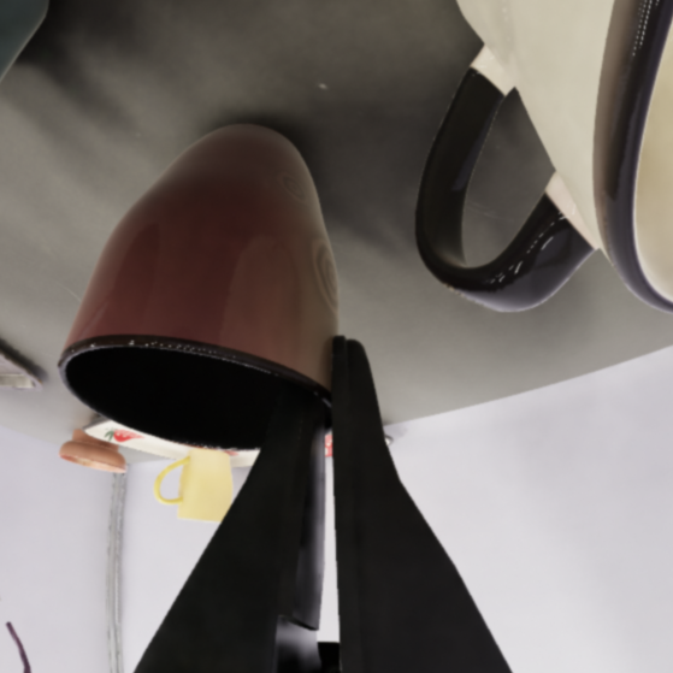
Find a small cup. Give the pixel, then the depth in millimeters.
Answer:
(251, 318), 64 millimeters

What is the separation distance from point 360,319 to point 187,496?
40.5 centimetres

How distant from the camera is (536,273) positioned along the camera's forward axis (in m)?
0.05

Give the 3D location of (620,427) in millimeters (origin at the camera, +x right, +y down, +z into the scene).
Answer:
(278, 91, 300)

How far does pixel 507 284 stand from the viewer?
5.6cm

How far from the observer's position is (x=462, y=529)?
1.179ft

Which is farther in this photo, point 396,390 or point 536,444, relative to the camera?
point 536,444

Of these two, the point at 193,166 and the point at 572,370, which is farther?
the point at 572,370

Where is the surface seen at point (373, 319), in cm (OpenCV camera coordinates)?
(2.1, -1.0, 22.1)

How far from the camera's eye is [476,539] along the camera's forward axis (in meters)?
0.35

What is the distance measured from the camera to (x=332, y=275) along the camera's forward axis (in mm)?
90

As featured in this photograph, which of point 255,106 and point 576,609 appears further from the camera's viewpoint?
point 576,609

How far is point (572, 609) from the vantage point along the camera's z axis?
0.25 metres

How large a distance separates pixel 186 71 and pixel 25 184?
0.09 meters

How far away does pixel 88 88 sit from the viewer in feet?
0.29

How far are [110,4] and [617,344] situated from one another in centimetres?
36.3

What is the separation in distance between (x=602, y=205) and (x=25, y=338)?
34.6 cm

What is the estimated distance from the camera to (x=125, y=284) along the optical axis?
61mm
